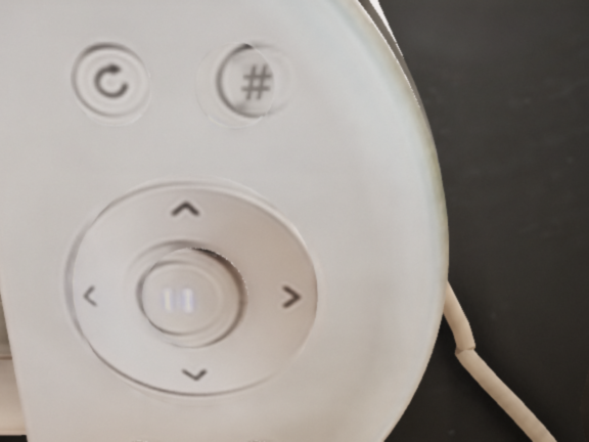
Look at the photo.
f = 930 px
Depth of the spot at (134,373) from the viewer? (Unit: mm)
I'd say 151 mm.
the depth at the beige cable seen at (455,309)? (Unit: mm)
Around 219 mm.
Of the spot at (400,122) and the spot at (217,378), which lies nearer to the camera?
The spot at (400,122) is in front.
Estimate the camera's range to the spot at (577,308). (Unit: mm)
232 mm.
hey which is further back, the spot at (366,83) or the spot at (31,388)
The spot at (31,388) is the farther one.
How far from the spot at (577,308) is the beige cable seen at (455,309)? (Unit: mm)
35 mm or so.
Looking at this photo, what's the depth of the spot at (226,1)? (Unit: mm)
Its depth is about 120 mm.
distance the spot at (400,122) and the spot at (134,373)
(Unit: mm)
Looks like 60 mm.
